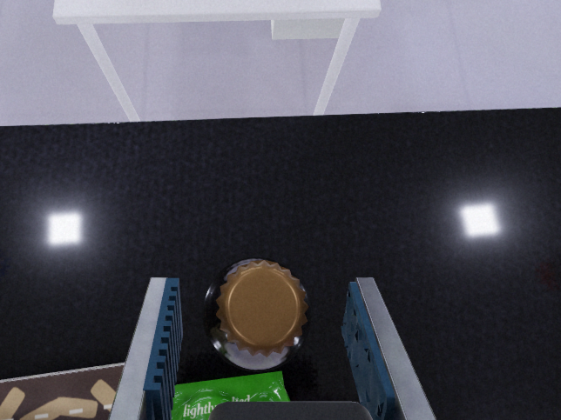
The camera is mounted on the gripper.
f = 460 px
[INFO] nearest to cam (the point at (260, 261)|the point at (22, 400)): The point at (260, 261).
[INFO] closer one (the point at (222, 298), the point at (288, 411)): The point at (288, 411).
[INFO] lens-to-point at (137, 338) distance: 12.4cm.
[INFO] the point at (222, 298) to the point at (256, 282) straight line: 1.3cm.
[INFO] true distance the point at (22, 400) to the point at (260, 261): 21.7cm.
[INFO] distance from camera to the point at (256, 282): 15.6cm.
